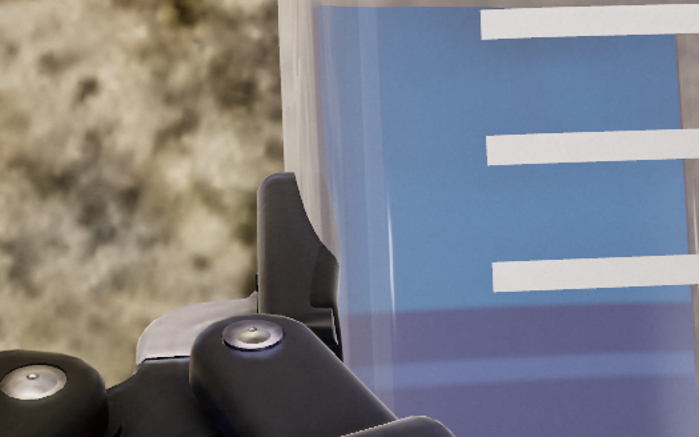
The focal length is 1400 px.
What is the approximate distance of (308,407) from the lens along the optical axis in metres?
0.110

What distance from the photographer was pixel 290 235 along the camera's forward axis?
0.146 metres

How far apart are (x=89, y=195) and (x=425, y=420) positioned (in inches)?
4.29

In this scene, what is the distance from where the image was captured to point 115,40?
0.655 ft

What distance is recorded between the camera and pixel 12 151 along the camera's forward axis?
199mm

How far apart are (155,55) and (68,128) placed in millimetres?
16

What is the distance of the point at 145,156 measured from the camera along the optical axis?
200mm

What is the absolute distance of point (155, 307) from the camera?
0.659ft

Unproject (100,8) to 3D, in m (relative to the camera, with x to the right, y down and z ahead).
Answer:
(-0.035, -0.030, 0.199)

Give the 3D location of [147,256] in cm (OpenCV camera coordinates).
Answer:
(-2.9, 0.5, 20.1)

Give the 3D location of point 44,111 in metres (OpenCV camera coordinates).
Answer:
(-0.044, -0.015, 0.199)

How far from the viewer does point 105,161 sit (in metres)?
0.200

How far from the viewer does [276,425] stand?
10.7 centimetres

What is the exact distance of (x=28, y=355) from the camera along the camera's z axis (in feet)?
0.387
